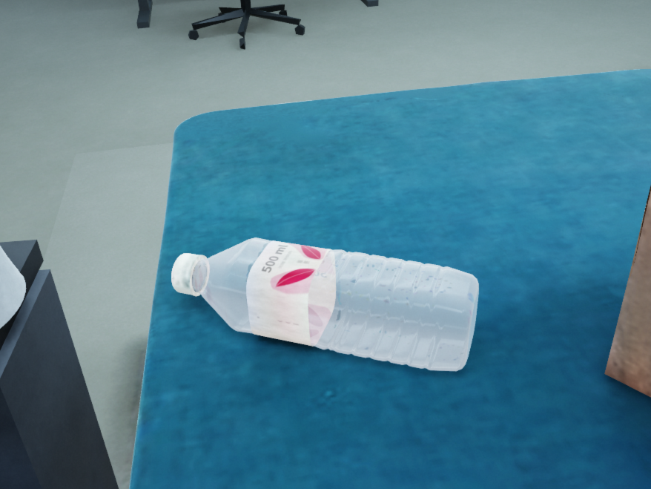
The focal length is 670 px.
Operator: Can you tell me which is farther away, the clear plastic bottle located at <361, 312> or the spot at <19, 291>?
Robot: The spot at <19, 291>.
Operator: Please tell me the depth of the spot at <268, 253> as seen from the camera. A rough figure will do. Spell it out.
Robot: Forty-eight centimetres.
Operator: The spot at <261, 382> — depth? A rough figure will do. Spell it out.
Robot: Forty-five centimetres.
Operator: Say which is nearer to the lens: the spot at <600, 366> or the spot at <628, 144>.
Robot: The spot at <600, 366>.
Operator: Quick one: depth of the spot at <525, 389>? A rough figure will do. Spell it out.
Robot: Forty-four centimetres.
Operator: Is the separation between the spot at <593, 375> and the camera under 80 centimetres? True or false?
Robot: True.
